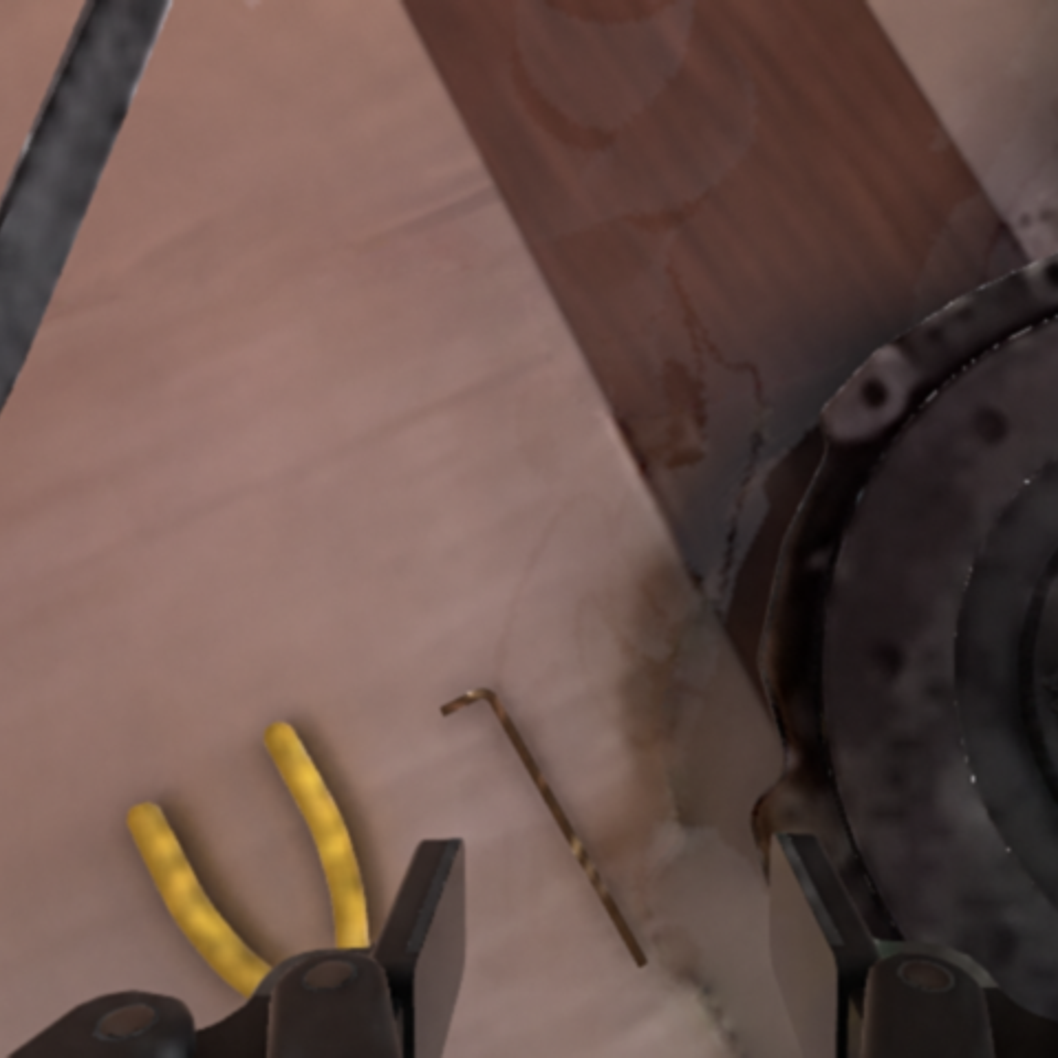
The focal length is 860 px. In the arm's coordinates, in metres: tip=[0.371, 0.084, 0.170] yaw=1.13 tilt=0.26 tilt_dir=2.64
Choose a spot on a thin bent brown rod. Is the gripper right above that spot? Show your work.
Thin bent brown rod: at (459, 702)
Spot straight below the gripper: (602, 797)
Gap right in the picture ≈ -0.043 m
Gap up in the picture ≈ 0.027 m
Picture right, in the arm's axes = (cos(yaw), sin(yaw)) = (cos(1.13), sin(1.13)) = (0.427, 0.904)
Picture up, in the arm's axes = (-sin(yaw), cos(yaw)) = (-0.904, 0.427)
Move = gap right × picture right + gap up × picture up = -0.043 × (0.427, 0.904) + 0.027 × (-0.904, 0.427) = (-0.043, -0.027) m
Goal = tip + move = (0.371, 0.084) + (-0.043, -0.027) = (0.328, 0.057) m
Distance to move = √((-0.043)² + (-0.027)²) = 0.051 m
Lined up (within 0.02 m)? 0.051 ≥ 0.02, so no
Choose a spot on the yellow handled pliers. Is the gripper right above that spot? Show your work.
Yellow handled pliers: at (179, 900)
Spot straight below the gripper: (602, 797)
Gap right in the picture ≈ -0.116 m
Gap up in the picture ≈ -0.025 m
Picture right, in the arm's axes = (cos(yaw), sin(yaw)) = (cos(1.13), sin(1.13)) = (0.427, 0.904)
Picture up, in the arm's axes = (-sin(yaw), cos(yaw)) = (-0.904, 0.427)
Move = gap right × picture right + gap up × picture up = -0.116 × (0.427, 0.904) + (-0.025) × (-0.904, 0.427) = (-0.027, -0.116) m
Goal = tip + move = (0.371, 0.084) + (-0.027, -0.116) = (0.344, -0.032) m
Distance to move = √((-0.027)² + (-0.116)²) = 0.119 m
Lined up (within 0.02 m)? 0.119 ≥ 0.02, so no
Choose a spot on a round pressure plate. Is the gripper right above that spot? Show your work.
Round pressure plate: at (803, 787)
Spot straight below the gripper: (602, 797)
Gap right in the picture ≈ 0.050 m
Gap up in the picture ≈ 0.007 m
Picture right, in the arm's axes = (cos(yaw), sin(yaw)) = (cos(1.13), sin(1.13)) = (0.427, 0.904)
Picture up, in the arm's axes = (-sin(yaw), cos(yaw)) = (-0.904, 0.427)
Move = gap right × picture right + gap up × picture up = 0.050 × (0.427, 0.904) + 0.007 × (-0.904, 0.427) = (0.015, 0.048) m
Goal = tip + move = (0.371, 0.084) + (0.015, 0.048) = (0.386, 0.132) m
Distance to move = √(0.015² + 0.048²) = 0.050 m
Lined up (within 0.02 m)? 0.050 ≥ 0.02, so no
